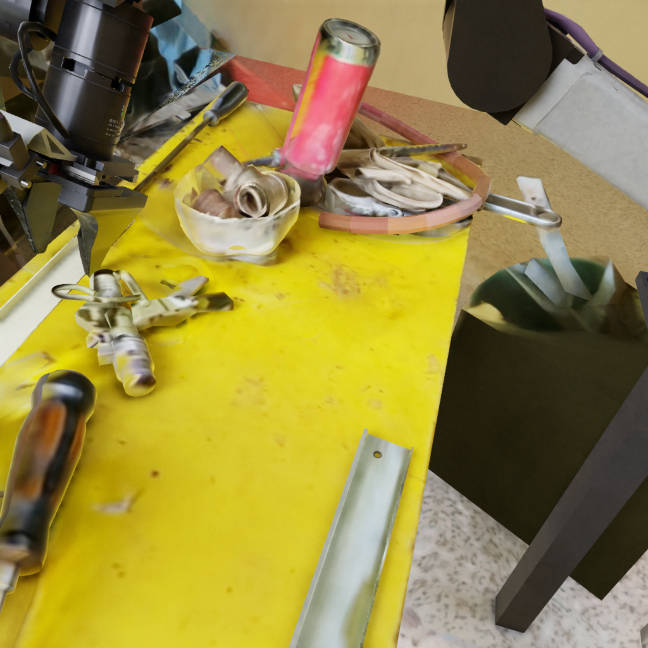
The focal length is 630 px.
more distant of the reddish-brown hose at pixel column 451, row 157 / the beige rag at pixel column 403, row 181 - the reddish-brown hose
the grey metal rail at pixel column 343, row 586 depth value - 358 millimetres
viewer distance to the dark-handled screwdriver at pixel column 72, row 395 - 393 millimetres
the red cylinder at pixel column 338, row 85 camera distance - 570 millimetres
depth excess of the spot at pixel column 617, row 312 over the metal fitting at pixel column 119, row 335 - 498 millimetres
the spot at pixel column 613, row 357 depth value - 865 millimetres
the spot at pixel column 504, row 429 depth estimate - 944 millimetres
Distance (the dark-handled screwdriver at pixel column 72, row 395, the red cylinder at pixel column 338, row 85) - 357 millimetres
